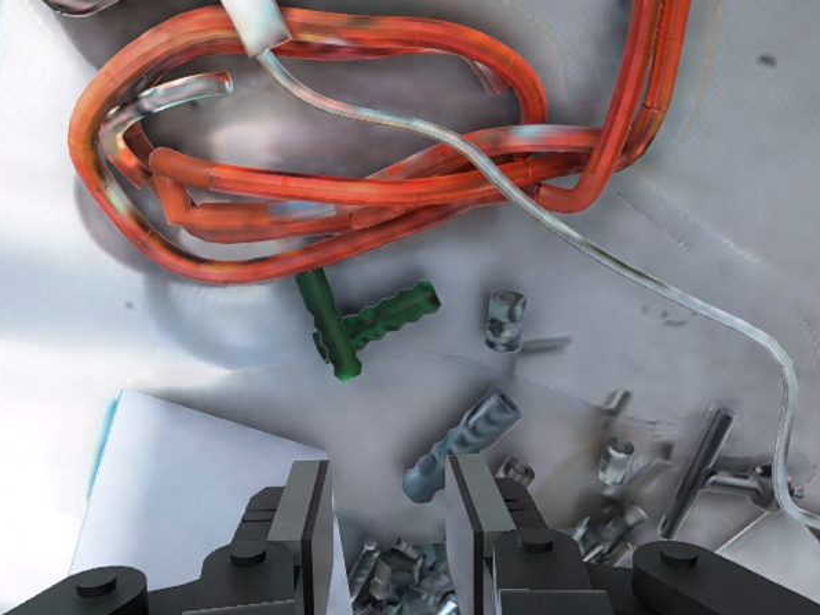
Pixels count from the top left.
Input: Is point x=138, y=181 on the left or right of the gripper as seen in the photo?
Options: right | left
Output: left
Input: Is the arm lined up on the long green wall plug located at x=419, y=299, give or take 1.9 cm?
Options: Yes | No
Output: No
Input: What is the distance that the fingertips are from the short grey wall plug located at x=498, y=338?
Options: 8 cm | 2 cm | 4 cm | 16 cm
Output: 8 cm
Input: Say how far the tool tip is from the orange coiled cable located at x=321, y=210.
Options: 13 cm | 8 cm | 20 cm | 32 cm
Output: 8 cm
